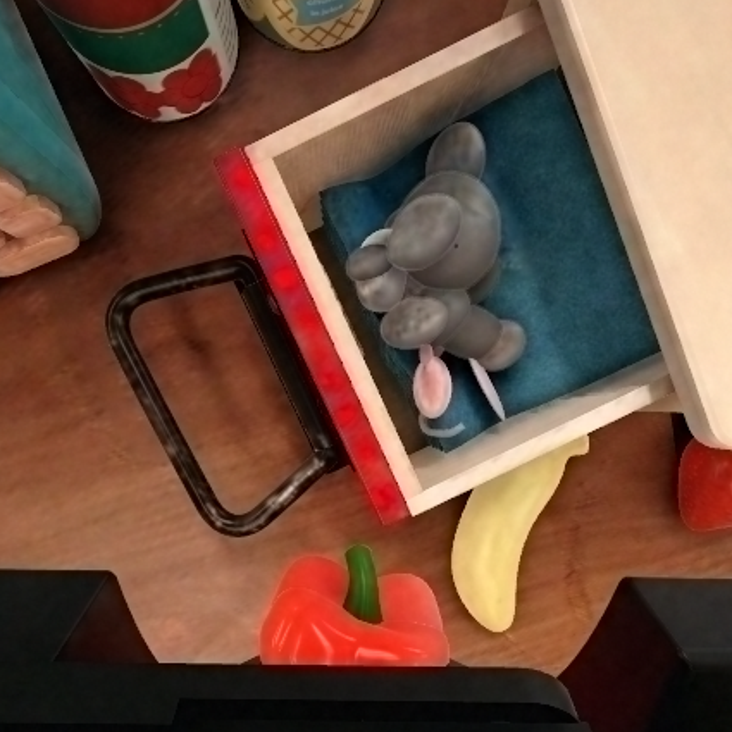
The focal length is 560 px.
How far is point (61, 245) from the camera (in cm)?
21.4
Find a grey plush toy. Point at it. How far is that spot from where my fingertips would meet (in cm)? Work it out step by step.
Where the fingertips would meet: at (348, 662), depth: about 15.7 cm
Grey plush toy: at (450, 240), depth: about 15.9 cm
Ahead = object depth - fingertip depth = 15.9 - 15.7 = 0.2 cm
Right of the fingertips: about 2.9 cm
Down from the fingertips: about -12.0 cm
Distance = sqrt(ahead^2 + right^2 + down^2) = sqrt(0.2^2 + 2.9^2 + (-12.0)^2) = 12.3 cm
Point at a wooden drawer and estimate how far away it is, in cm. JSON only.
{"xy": [316, 374], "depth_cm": 15.8}
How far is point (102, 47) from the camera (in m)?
0.186
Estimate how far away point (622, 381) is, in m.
0.180
